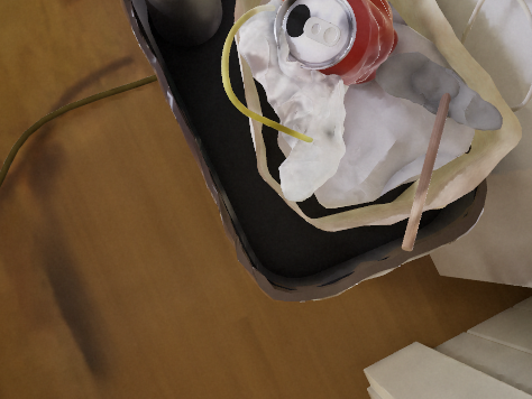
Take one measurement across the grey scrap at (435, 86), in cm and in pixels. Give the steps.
Physical size: about 9.0 cm
Edges: (381, 63), (502, 116)
Apparent size = sqrt((502 - 381)^2 + (116 - 63)^2) = 132 px
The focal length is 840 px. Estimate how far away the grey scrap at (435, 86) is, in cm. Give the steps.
Distance from the camera = focal length * physical size / apparent size = 840 * 9.0 / 132 = 57.3 cm
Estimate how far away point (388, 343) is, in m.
1.209
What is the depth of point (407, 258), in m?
0.690
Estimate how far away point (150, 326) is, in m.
1.184
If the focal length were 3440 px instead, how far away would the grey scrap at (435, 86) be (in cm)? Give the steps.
Distance from the camera = focal length * physical size / apparent size = 3440 * 9.0 / 132 = 234.5 cm
